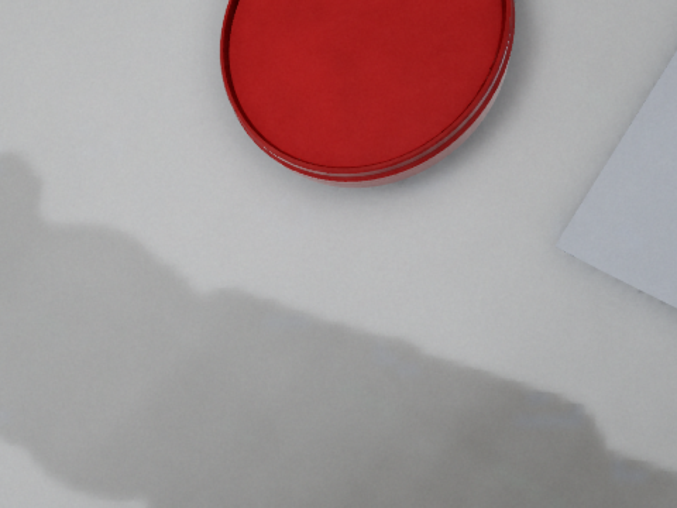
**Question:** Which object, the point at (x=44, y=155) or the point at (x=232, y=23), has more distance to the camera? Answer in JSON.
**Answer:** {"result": "point at (x=44, y=155)"}

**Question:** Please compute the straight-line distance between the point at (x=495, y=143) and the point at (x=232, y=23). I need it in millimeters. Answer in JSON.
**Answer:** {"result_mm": 67}

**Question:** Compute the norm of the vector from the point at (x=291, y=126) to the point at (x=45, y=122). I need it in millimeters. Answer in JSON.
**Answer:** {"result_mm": 82}

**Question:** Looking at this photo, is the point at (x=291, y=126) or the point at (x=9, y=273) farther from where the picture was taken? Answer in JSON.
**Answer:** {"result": "point at (x=9, y=273)"}

